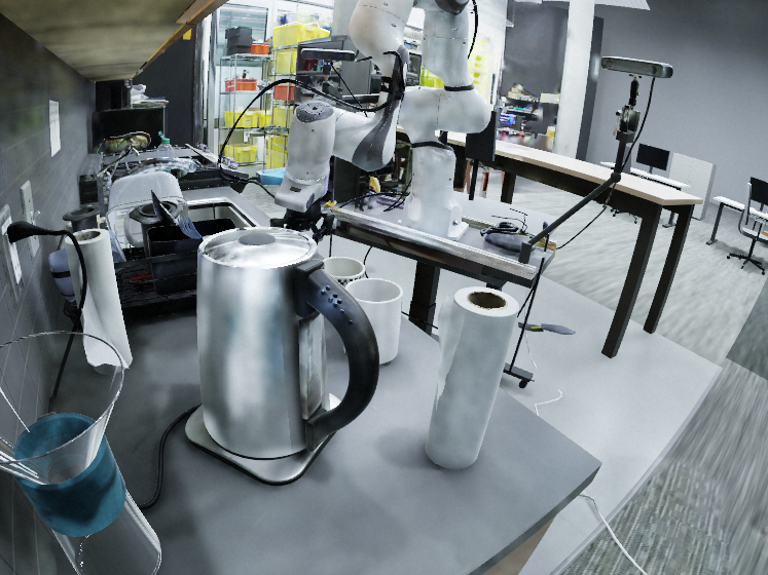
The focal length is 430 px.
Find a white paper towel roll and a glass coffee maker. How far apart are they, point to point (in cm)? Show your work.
White paper towel roll: pixel (471, 397), depth ~ 41.7 cm
Glass coffee maker: pixel (60, 388), depth ~ 26.3 cm
Difference in the image plane ~ 34.3 cm
Depth difference = 41.7 - 26.3 = 15.4 cm
Straight-line distance = sqrt(difference in the image plane**2 + depth difference**2) = sqrt(34.3**2 + 15.4**2) = 37.6 cm
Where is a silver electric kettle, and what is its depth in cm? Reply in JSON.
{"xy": [279, 406], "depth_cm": 40.7}
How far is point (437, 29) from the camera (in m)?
0.867
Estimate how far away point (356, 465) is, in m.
0.457
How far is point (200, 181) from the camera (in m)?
1.583
